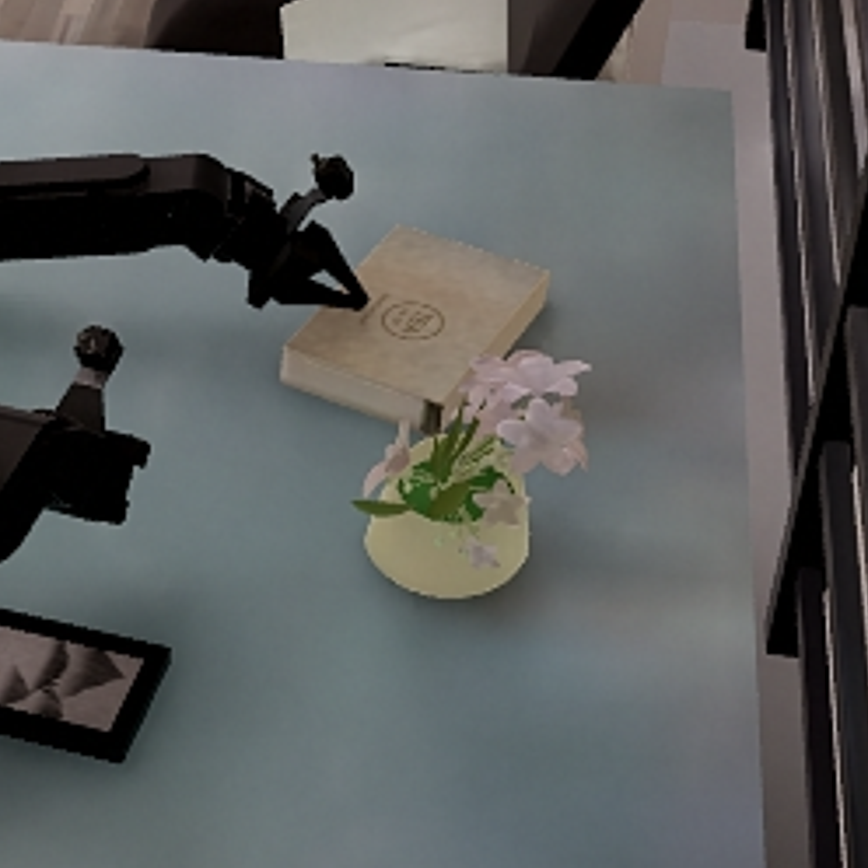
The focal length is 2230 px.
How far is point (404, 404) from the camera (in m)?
1.896
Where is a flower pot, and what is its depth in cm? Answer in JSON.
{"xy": [421, 540], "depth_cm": 172.2}
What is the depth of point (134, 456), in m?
1.632
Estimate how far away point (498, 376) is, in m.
1.707
